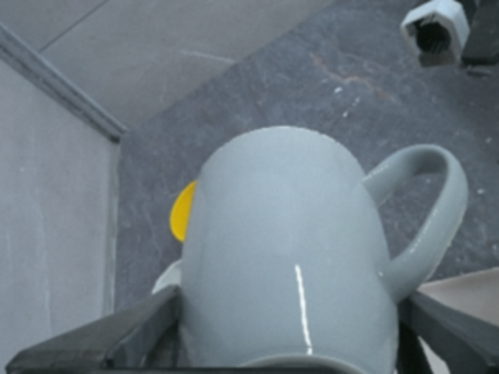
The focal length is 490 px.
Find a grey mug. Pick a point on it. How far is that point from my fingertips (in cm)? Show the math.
Where the fingertips would meet: pixel (286, 300), depth ≈ 18.1 cm
Grey mug: pixel (265, 192), depth ≈ 16.3 cm
Ahead = object depth - fingertip depth = 16.3 - 18.1 = -1.8 cm
Right of the fingertips ≈ -0.8 cm
Down from the fingertips ≈ -4.0 cm
Distance = √(ahead² + right² + down²) = √((-1.8)² + (-0.8)² + (-4.0)²) = 4.5 cm
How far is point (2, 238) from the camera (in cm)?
59.5
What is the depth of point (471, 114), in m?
0.515
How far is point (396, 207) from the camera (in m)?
0.504
